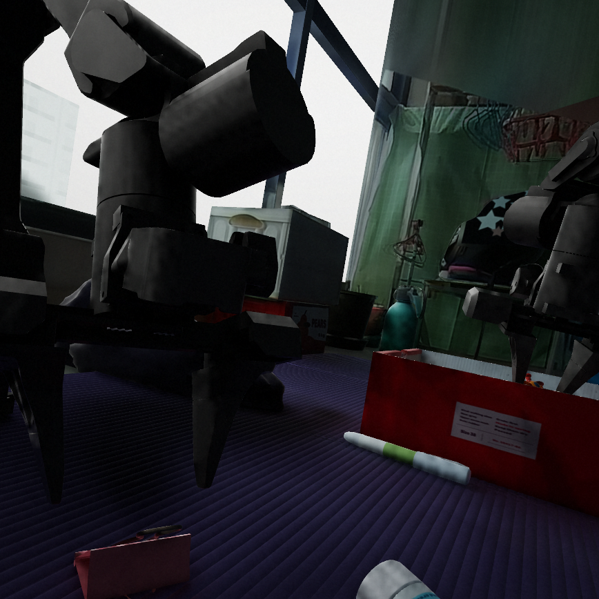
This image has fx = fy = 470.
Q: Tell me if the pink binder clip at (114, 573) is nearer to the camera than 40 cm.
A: yes
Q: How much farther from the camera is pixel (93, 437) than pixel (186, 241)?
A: 21.5 cm
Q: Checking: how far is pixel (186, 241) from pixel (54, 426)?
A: 10.8 cm
